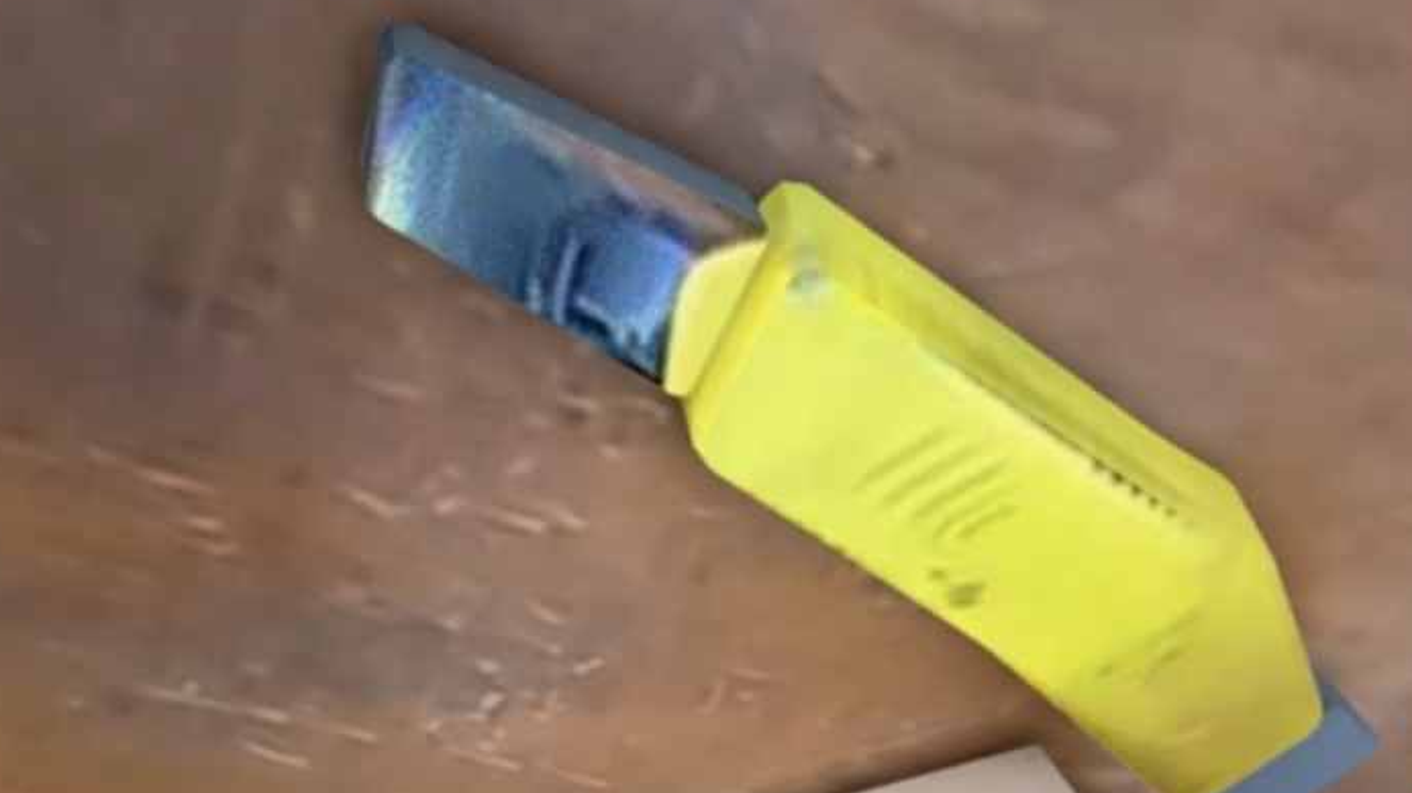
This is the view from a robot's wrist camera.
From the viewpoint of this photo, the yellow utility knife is 15.2cm away.
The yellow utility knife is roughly 3.1cm across.
